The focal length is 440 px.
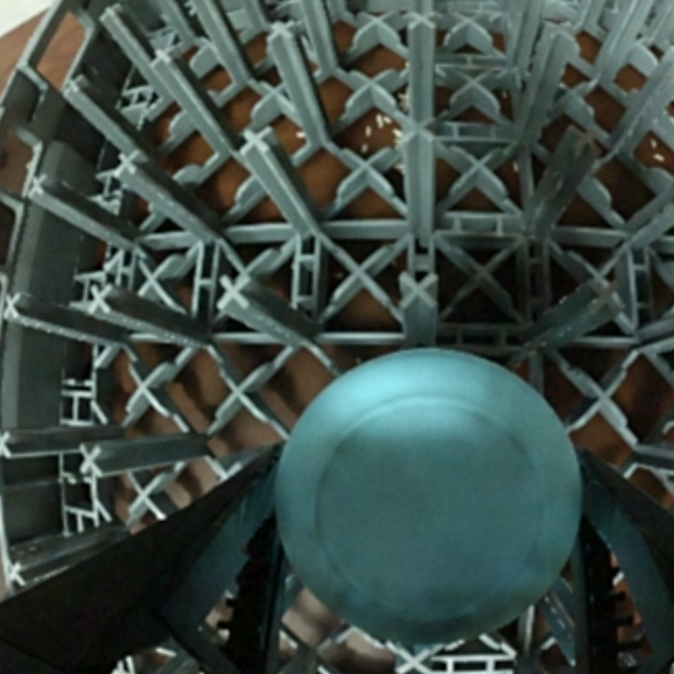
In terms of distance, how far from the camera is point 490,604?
0.064 m

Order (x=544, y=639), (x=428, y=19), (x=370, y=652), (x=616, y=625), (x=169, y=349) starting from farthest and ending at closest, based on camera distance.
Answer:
(x=169, y=349), (x=370, y=652), (x=544, y=639), (x=428, y=19), (x=616, y=625)

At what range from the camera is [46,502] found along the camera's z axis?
0.710ft

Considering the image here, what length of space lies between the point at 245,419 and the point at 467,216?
0.147 meters

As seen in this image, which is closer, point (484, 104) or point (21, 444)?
point (21, 444)

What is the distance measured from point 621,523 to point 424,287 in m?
0.078

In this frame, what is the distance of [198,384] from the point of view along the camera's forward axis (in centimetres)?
22.7

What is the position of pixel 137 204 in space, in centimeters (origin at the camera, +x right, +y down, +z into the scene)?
(-12.8, -8.4, 25.5)

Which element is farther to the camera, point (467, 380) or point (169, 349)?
point (169, 349)

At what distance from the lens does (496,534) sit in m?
0.066

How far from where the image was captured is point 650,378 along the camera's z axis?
0.595 feet

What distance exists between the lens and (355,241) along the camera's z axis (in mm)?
222

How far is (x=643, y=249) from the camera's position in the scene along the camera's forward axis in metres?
0.174

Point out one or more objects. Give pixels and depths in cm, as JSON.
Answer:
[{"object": "grey dishwasher rack", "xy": [71, 193], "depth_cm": 17.3}]

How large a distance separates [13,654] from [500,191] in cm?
21.6

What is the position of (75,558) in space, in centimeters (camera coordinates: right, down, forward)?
(-12.6, 9.9, 16.5)

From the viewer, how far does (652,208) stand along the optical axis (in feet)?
0.494

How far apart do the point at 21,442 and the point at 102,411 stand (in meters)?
0.070
